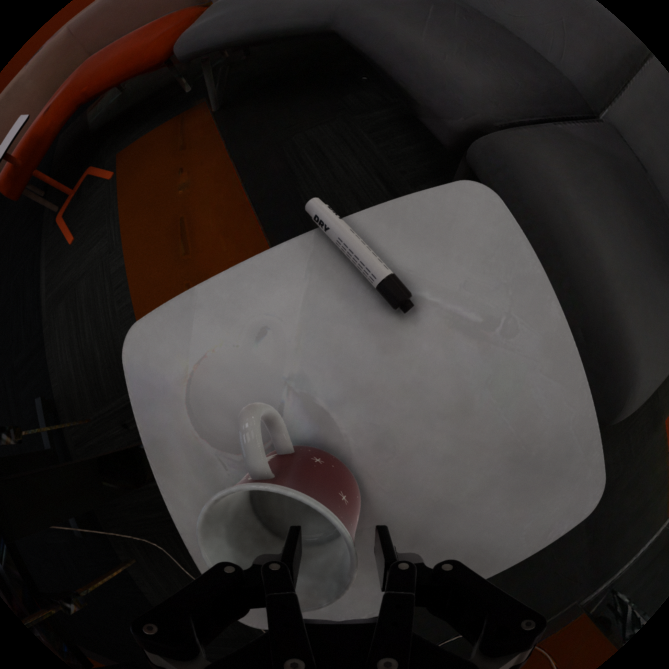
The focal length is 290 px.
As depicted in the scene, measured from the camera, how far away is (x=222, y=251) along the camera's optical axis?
37.10 inches

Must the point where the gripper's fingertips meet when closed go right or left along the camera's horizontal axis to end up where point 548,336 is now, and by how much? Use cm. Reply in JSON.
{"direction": "right", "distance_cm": 17.9}

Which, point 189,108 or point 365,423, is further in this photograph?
point 189,108

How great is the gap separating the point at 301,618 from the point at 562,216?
64.2cm

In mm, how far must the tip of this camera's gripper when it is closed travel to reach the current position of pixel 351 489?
43

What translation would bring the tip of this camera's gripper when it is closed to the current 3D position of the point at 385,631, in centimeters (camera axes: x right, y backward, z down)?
(1.4, 8.4, -2.7)

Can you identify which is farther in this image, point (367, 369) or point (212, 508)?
point (367, 369)

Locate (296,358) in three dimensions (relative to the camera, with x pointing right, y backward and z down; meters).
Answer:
(-0.029, -0.223, 0.018)

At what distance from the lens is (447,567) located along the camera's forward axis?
0.291 ft

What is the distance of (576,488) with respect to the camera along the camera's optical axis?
0.181 metres

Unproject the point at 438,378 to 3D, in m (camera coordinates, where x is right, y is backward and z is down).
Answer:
(0.078, -0.209, 0.033)

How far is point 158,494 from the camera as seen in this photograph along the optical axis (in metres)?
0.872

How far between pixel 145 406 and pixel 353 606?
27.6cm

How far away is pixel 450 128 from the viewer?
503 mm

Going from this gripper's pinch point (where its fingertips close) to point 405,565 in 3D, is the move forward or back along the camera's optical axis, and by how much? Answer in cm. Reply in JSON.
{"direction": "back", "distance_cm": 4.4}

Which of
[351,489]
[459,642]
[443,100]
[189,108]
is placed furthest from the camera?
[189,108]

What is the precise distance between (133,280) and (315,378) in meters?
1.134

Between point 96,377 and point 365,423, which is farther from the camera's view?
point 96,377

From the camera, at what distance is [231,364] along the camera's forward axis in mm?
228

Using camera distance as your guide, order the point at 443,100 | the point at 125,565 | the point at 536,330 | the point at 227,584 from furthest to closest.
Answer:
1. the point at 443,100
2. the point at 125,565
3. the point at 536,330
4. the point at 227,584

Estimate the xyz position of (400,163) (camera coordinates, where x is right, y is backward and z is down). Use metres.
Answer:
(0.237, -0.911, -0.613)

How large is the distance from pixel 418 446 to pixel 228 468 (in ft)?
0.516

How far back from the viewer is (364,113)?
3.138ft

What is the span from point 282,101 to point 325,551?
1.487 metres

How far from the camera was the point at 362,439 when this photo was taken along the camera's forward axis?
211 mm

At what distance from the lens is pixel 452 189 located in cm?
22.5

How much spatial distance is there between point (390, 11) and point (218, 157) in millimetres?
880
